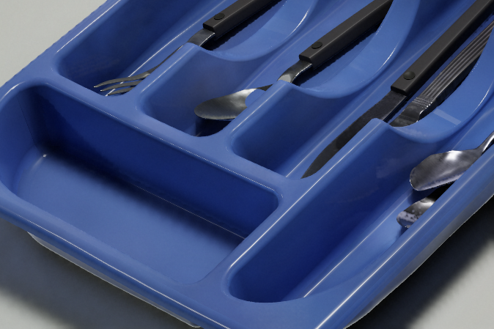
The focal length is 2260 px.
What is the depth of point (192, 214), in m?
1.229
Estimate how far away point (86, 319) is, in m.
1.192
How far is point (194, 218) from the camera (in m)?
1.227
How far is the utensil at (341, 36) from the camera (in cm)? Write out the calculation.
Actual size ≈ 1.3 cm
Edge pixels: (335, 27), (348, 45)
Size in pixels = √((348 - 335)² + (45 - 27)²) = 22 px
Distance from the camera = focal length · actual size / size in pixels = 2260 · 1.3 / 22 = 133.5 cm
